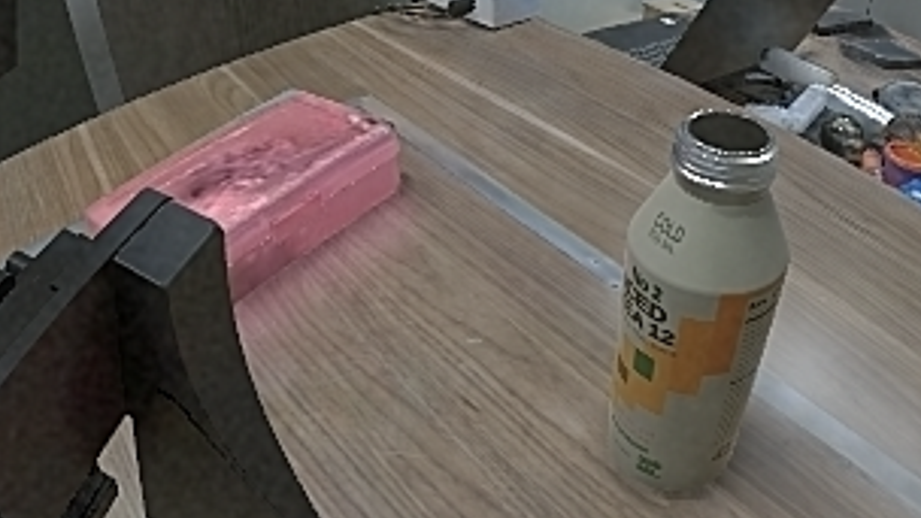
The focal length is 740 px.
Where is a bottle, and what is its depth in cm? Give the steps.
Location: (677, 392)
Opposite edges: (621, 292), (775, 308)
Apparent span = √((775 - 621)² + (308 - 292)²) = 155 px
True span ≈ 6.1 cm
Distance from the camera = focal length · true span / apparent span = 740 · 6.1 / 155 = 29.1 cm
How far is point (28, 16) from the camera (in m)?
1.302
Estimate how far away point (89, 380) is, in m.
0.114
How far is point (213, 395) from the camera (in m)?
0.130
